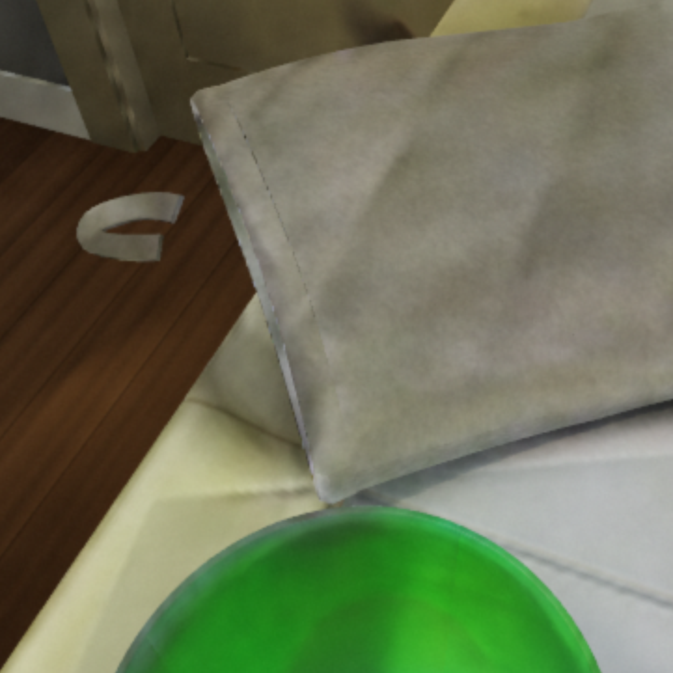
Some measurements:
How far is the surface at (54,642) from where the picture was taken? Tell me briefly.
The surface at (54,642) sits about 0.238 m away.

Can you tell how far the surface at (239,483) is from the camera? Tell me briefly.
Somewhere near 0.264 m.

Need depth of the surface at (49,150) from the camera. Tell me briefly.
I'd estimate 1.846 m.

Tell which is farther away: the surface at (271,509) or the surface at (500,99). Tell me briefly.
The surface at (500,99) is further away.

Quick one: depth of the surface at (211,267)? Tell me briefly.
Roughly 1.601 m.

distance camera the surface at (429,632)
Tell me briefly.
Around 0.186 m.

How far is the surface at (500,99) located from the surface at (429,632)? Tell me briefly.
Somewhere around 0.199 m.

